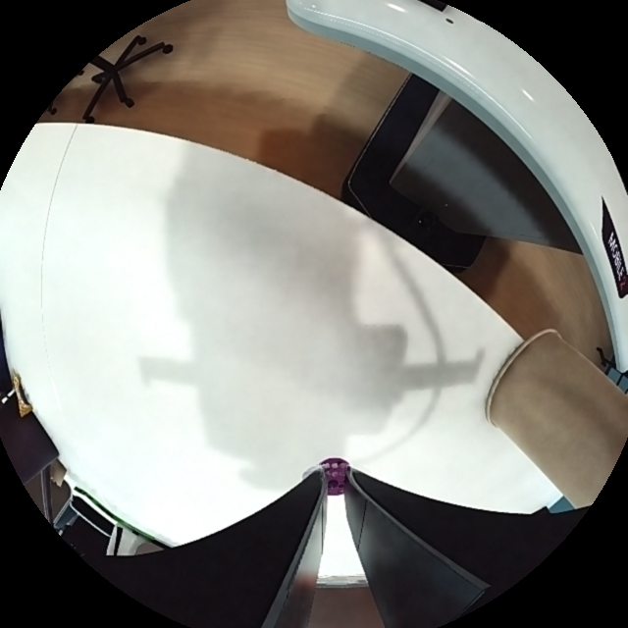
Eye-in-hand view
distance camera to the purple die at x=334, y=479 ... 6.9 centimeters
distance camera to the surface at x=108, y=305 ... 9.1 centimeters
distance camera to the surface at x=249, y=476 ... 12.7 centimeters
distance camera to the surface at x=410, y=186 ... 52.1 centimeters
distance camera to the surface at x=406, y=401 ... 10.4 centimeters
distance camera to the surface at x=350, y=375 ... 9.9 centimeters
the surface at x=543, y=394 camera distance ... 6.7 centimeters
